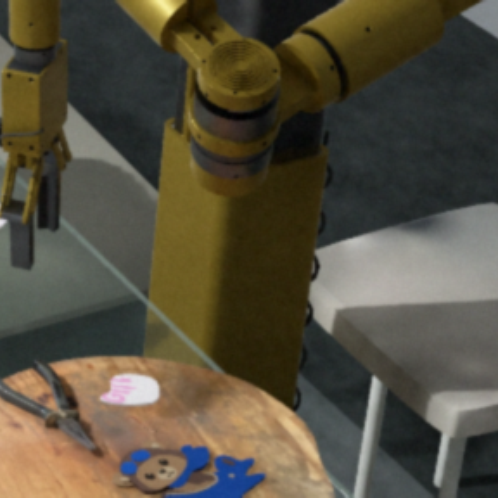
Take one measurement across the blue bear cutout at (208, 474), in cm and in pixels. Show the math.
Actual size ≈ 13.5 cm
Opposite edges: (119, 465), (262, 480)
Size in pixels = √((262 − 119)² + (480 − 465)²) = 144 px
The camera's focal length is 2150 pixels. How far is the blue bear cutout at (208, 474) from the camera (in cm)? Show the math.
Distance from the camera = focal length × actual size ÷ size in pixels = 2150 × 13.5 ÷ 144 = 201.6 cm
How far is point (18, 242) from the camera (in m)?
2.213
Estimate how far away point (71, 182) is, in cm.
408.7
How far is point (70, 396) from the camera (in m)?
2.111
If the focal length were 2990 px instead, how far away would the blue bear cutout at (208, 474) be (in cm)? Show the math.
Distance from the camera = focal length × actual size ÷ size in pixels = 2990 × 13.5 ÷ 144 = 280.3 cm
